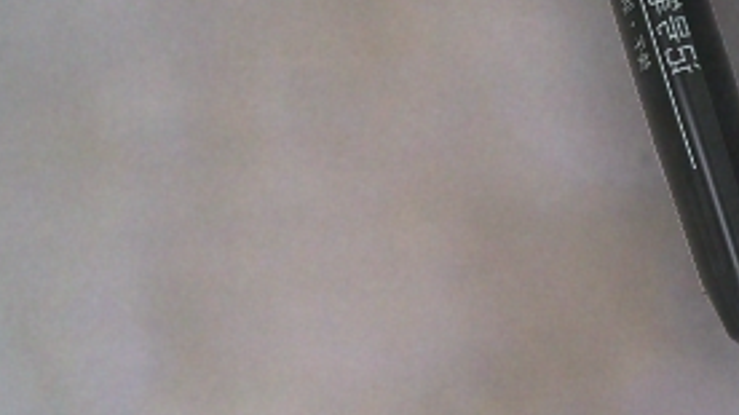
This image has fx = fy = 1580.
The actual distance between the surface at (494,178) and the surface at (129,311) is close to 1.7 inches.
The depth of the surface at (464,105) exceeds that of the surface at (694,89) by 1.0 inches.
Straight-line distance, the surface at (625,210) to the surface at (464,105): 0.9 inches.
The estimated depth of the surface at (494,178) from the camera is 7.1 inches.
